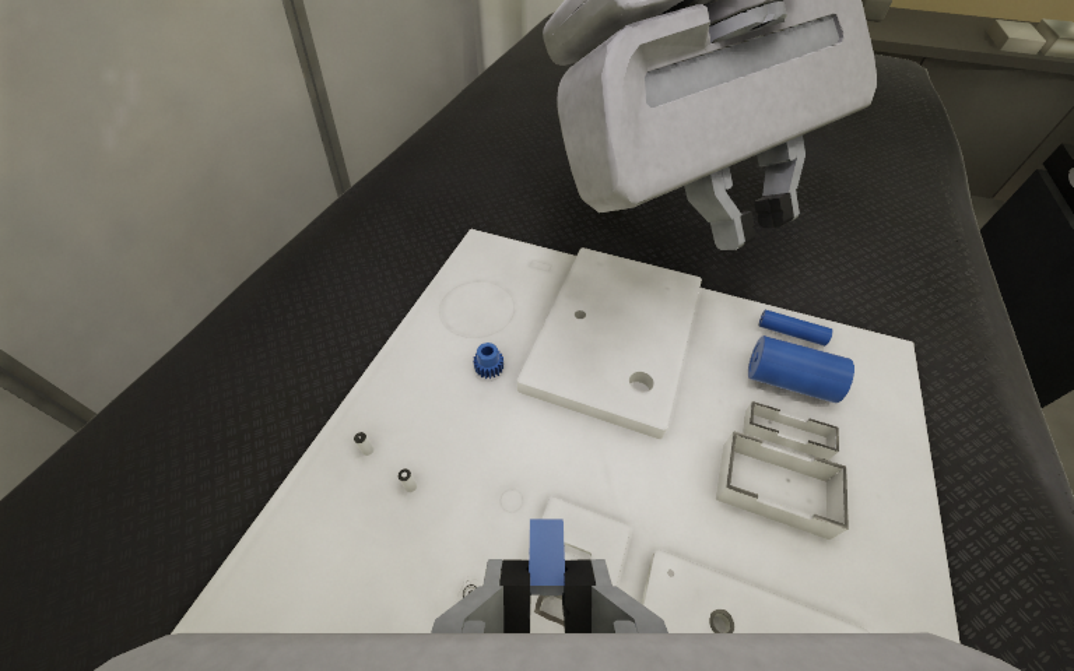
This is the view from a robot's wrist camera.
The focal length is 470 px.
From this photo, how wide is the large blue cylinder at pixel (779, 371) (centimeters)?

3.2 cm

What's the 3D distance the large blue cylinder at pixel (779, 371) to the thin blue cylinder at pixel (772, 318) (centimeters)?

6.1 cm

